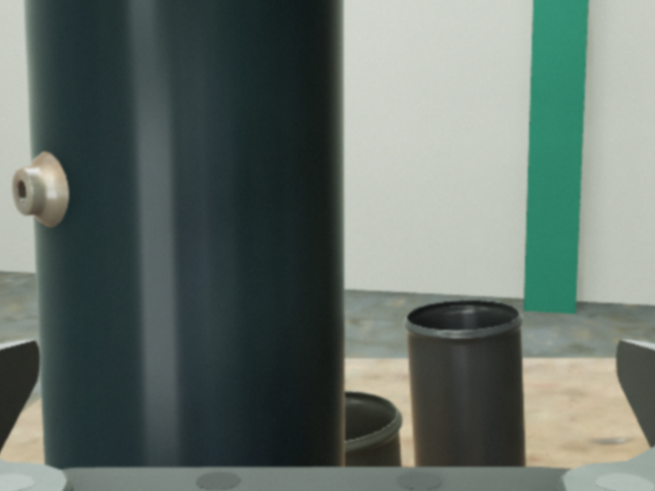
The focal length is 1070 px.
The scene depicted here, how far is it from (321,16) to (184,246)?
2.64 inches

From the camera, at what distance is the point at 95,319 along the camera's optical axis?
0.263 metres

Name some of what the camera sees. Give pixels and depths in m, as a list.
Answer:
- grey cylinder [478,401]: 0.761 m

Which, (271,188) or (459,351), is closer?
(271,188)

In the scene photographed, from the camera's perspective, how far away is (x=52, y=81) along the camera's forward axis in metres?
0.261

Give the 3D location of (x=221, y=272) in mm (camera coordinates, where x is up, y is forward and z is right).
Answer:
(-7, 258, -26)

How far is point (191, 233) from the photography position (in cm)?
25.5

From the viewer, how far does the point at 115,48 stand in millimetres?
249

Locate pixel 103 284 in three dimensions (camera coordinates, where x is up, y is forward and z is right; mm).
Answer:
(-10, 260, -54)

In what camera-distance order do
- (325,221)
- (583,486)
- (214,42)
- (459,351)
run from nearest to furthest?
(583,486), (214,42), (325,221), (459,351)

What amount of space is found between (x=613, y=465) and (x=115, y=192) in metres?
0.181

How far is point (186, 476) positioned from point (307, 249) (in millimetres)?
165

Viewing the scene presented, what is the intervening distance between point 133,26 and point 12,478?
17.2cm

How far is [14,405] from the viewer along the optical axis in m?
0.176

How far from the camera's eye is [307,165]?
0.268 metres

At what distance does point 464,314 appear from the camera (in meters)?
0.833

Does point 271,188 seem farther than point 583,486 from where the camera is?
Yes

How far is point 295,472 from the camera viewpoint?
109 mm
